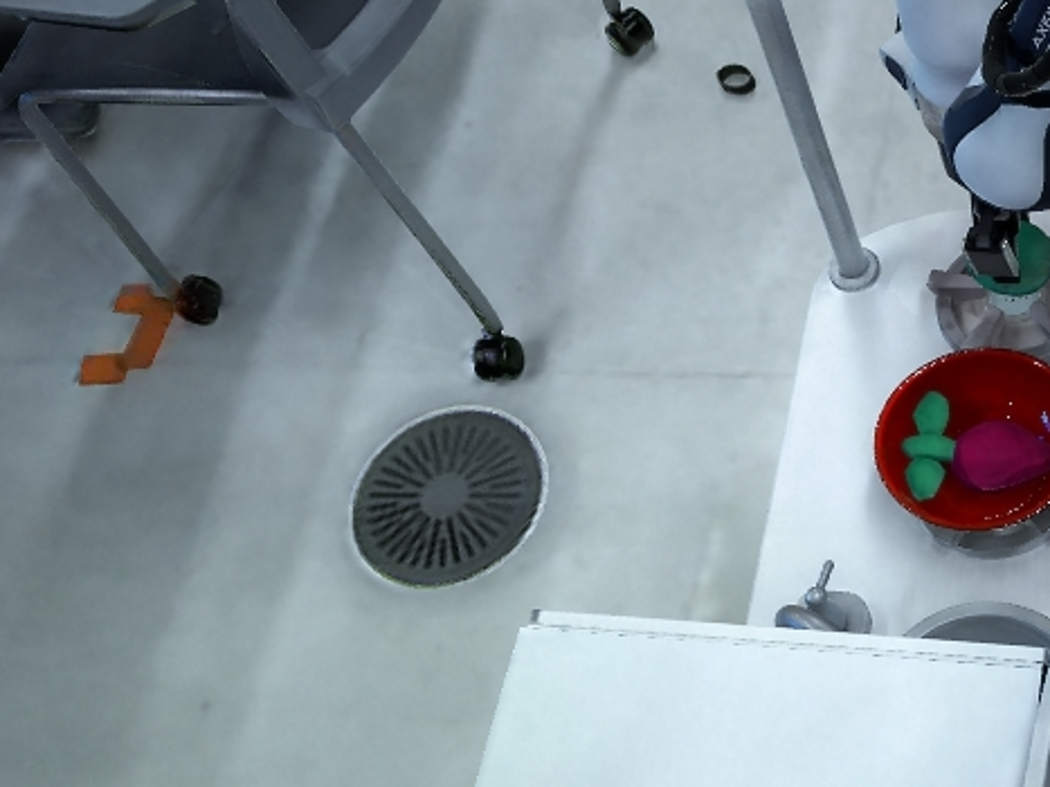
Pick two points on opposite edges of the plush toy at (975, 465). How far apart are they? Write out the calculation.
Real size ≈ 9.4 cm
Edges: (908, 438), (1023, 485)
Apparent size = √((1023 − 908)² + (485 − 438)²) = 124 px
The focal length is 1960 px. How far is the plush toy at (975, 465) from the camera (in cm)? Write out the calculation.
Depth = focal length × real size ÷ apparent size = 1960 × 9.4 ÷ 124 = 148.6 cm
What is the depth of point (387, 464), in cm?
224.1
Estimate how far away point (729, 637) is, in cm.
107.8
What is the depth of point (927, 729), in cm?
101.8
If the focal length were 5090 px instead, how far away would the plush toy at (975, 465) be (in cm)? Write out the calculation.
Depth = focal length × real size ÷ apparent size = 5090 × 9.4 ÷ 124 = 385.9 cm
